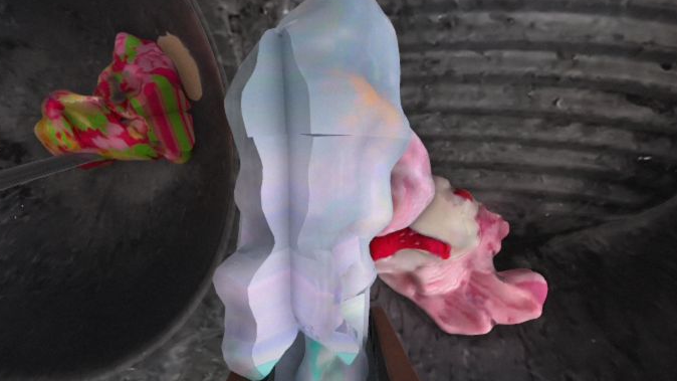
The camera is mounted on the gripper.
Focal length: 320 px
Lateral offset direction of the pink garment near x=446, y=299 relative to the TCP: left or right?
right
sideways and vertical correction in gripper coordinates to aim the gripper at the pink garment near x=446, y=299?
13.5 centimeters right, 10.3 centimeters down
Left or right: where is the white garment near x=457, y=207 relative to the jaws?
right
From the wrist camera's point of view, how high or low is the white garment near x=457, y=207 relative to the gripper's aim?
0.6 centimeters up
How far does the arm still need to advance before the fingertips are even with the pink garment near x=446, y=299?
approx. 22.5 centimeters
